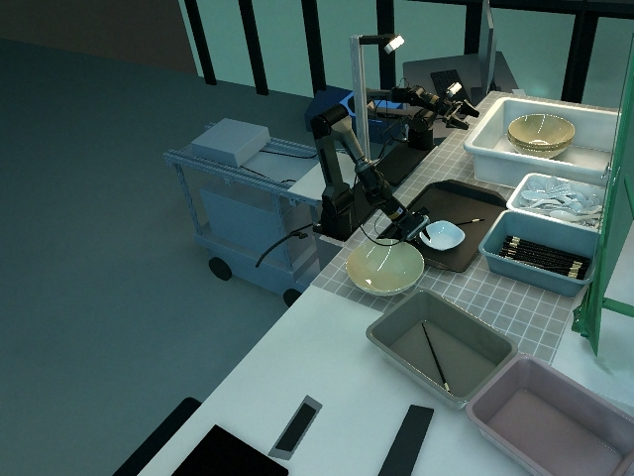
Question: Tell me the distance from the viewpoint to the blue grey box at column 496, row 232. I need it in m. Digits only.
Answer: 1.61

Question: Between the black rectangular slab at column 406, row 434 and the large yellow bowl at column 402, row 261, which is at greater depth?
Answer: large yellow bowl

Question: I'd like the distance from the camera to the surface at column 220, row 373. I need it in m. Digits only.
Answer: 2.35

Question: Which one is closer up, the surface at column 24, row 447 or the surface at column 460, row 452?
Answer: surface at column 460, row 452

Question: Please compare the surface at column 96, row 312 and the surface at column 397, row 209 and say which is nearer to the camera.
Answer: surface at column 397, row 209

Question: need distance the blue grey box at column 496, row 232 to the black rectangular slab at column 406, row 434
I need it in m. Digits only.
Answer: 0.69

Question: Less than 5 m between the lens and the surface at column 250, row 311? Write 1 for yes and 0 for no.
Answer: 1

